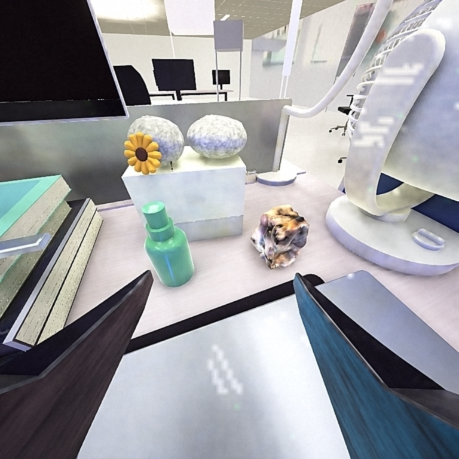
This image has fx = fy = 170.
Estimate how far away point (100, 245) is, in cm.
28.2
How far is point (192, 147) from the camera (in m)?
0.215
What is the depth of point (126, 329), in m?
0.083
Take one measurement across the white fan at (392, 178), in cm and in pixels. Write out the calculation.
Real size ≈ 27.2 cm
Edge pixels: (392, 32), (392, 269)
Size in the image = 269 − 32 = 237 px
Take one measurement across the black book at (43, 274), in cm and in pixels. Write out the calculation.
Real size ≈ 22.6 cm
Edge pixels: (7, 356), (77, 199)
Size in the image = √((77 − 7)² + (356 − 199)²) = 172 px
